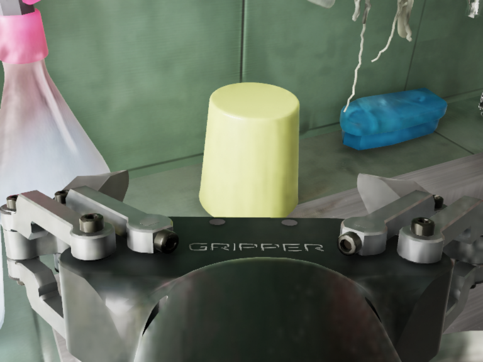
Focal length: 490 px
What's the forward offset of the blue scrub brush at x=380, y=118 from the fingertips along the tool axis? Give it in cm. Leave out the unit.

23.5

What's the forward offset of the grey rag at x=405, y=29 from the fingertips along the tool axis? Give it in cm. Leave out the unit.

18.2

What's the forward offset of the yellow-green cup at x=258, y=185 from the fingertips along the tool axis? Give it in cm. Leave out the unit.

11.7

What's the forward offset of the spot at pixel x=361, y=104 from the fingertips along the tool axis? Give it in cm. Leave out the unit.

26.5

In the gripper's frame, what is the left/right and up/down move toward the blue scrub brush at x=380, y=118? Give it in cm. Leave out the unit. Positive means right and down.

(13.7, 2.0)

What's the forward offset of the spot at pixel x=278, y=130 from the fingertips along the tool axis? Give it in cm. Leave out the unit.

11.3

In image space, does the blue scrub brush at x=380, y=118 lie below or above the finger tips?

above

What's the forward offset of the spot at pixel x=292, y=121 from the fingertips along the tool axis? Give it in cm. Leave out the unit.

12.1

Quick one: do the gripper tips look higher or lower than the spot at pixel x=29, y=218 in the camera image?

higher

